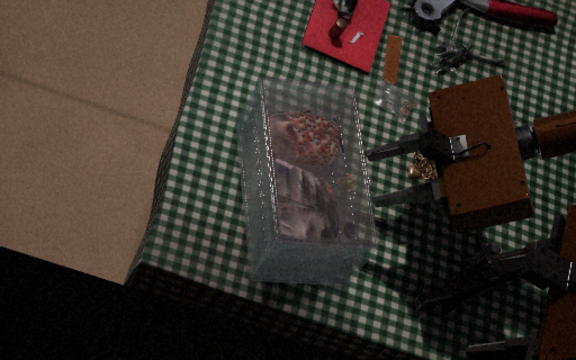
* **camera-to-red handled hole punch pliers at 512,9 distance:** 1.75 m
* **the brown cylinder at 332,34 z-depth:** 1.64 m
* **the surface at 369,155 depth value:** 1.49 m
* **depth reading for the small clear plastic bag at 387,91:** 1.64 m
* **the orange strip at 390,62 z-depth:** 1.66 m
* **viewer distance to the clear plastic box at 325,158:** 1.44 m
* **estimated depth of the surface at 17,353:** 1.05 m
